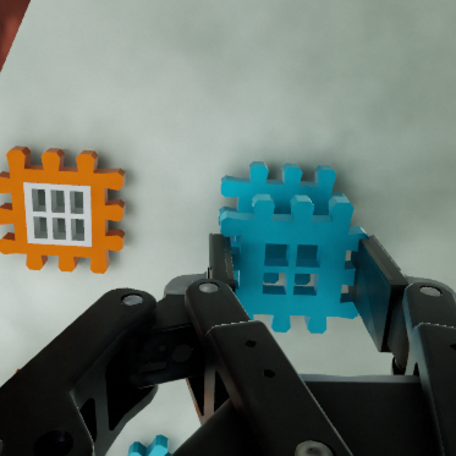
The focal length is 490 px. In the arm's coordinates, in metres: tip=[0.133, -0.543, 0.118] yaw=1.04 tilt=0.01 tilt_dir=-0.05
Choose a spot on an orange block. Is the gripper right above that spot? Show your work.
Orange block: at (58, 175)
Where the gripper would land: (278, 229)
Offset right in the picture ≈ -0.083 m
Offset up in the picture ≈ 0.022 m
Picture right, in the arm's axes = (cos(yaw), sin(yaw)) = (cos(1.04), sin(1.04)) = (0.506, 0.862)
Picture up, in the arm's axes = (-sin(yaw), cos(yaw)) = (-0.862, 0.506)
Move = offset right × picture right + offset up × picture up = -0.083 × (0.506, 0.862) + 0.022 × (-0.862, 0.506) = (-0.061, -0.060) m
Goal = tip + move = (0.133, -0.543) + (-0.061, -0.060) = (0.072, -0.603) m
Distance to move = √((-0.061)² + (-0.060)²) = 0.086 m
Lined up (within 0.02 m)? 0.086 ≥ 0.02, so no
